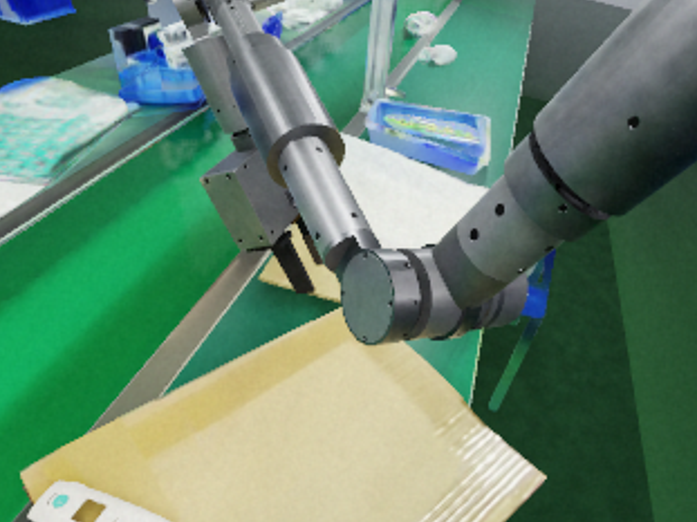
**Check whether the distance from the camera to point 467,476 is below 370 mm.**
no

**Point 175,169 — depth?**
about 981 mm

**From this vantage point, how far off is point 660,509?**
about 1259 mm

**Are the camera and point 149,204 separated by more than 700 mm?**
yes

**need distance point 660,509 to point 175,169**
about 1548 mm

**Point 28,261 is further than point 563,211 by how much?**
about 516 mm

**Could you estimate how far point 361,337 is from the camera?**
about 302 mm

